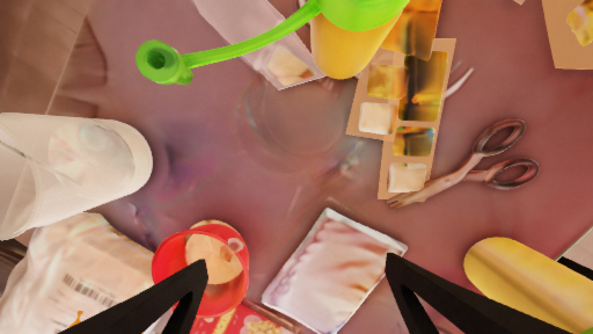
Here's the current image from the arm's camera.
For this image, determine the depth of the scissors near x=440, y=181. In m, please. Digits only. Answer: 0.195
For this image, determine the depth of the flat tan packaging near x=418, y=126. In m, please. Digits only. Answer: 0.189
For this image, determine the depth of the surface at x=65, y=303. In m, please. Digits only. Answer: 0.211
For this image, determine the depth of the surface at x=324, y=36. In m, please. Digits only. Answer: 0.124
For this image, determine the depth of the surface at x=90, y=309. In m, please. Digits only. Answer: 0.213
For this image, determine the depth of the surface at x=395, y=30. In m, please. Digits only. Answer: 0.171
Camera-to-surface at x=568, y=290 range? In m, please. Digits only. Answer: 0.136
The surface at x=115, y=293: less than 0.16 m from camera? Answer: No.
